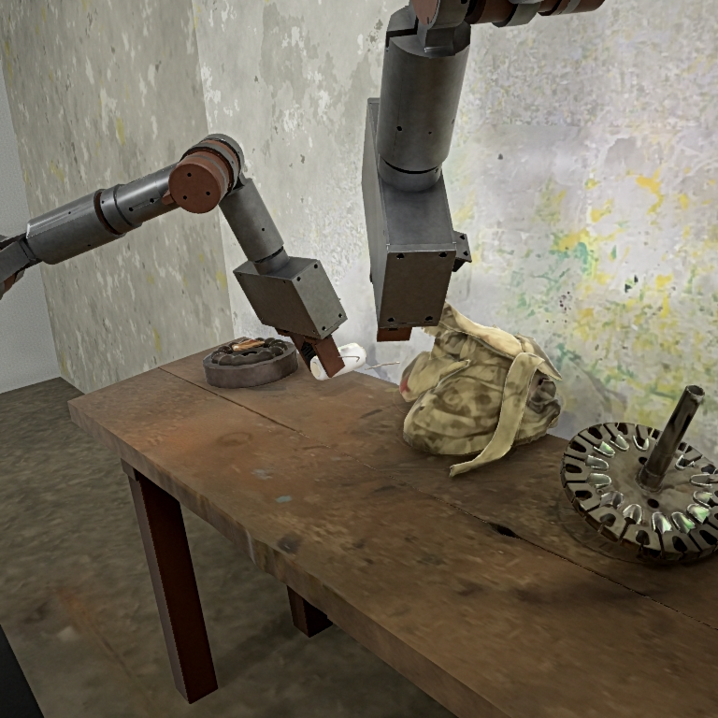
Next, the distance between the large slotted grey disc at (x=652, y=480) and point (x=180, y=549). Round it. Don't use digits.
seventy-four centimetres
how about point (x=336, y=585), is it farther than 110 centimetres from the camera
nope
Is point (x=180, y=549) less than 64 centimetres from the camera?
nope
Point (x=441, y=49) and the large slotted grey disc at (x=652, y=480): which one is nearer to the camera?
point (x=441, y=49)
Can you estimate how far point (x=611, y=81) is from point (x=336, y=585)? Round it. Don't use digits.
fifty-five centimetres
Point (x=441, y=49) is how far from point (x=231, y=488)? Round it. Don't use digits.
fifty-two centimetres
What distance is there between point (x=432, y=534) and point (x=610, y=104)? Round it. Don't use digits.
forty-six centimetres
